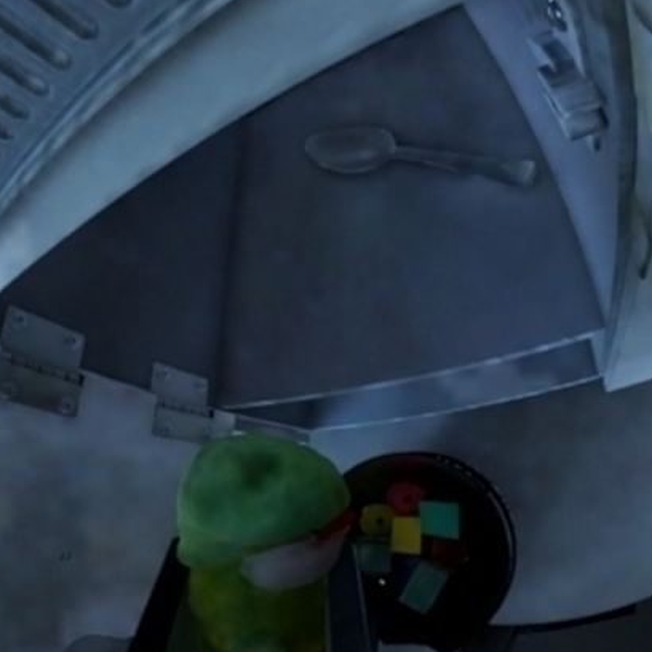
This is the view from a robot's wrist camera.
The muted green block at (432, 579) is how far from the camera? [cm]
Roughly 29.2 cm.
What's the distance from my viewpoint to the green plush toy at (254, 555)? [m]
About 0.077 m.
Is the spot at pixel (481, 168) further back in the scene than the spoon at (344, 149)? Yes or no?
no
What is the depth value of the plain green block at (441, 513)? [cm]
I'd say 31.1 cm.
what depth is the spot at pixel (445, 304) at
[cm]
Its depth is about 21.9 cm.
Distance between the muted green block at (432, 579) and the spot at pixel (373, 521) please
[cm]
I'd say 7.8 cm.
